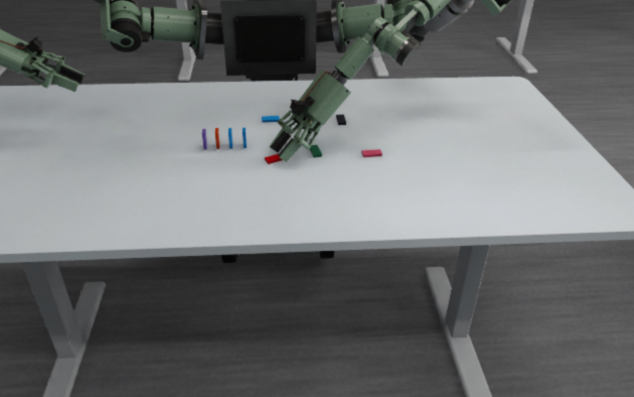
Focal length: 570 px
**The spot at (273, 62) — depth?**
1.70m.

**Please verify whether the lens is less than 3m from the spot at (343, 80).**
Yes.

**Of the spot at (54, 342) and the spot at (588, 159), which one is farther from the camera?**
The spot at (54, 342).

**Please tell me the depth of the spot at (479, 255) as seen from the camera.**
1.55m.

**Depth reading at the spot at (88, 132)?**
1.37m.

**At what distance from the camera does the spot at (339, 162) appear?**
1.27m.

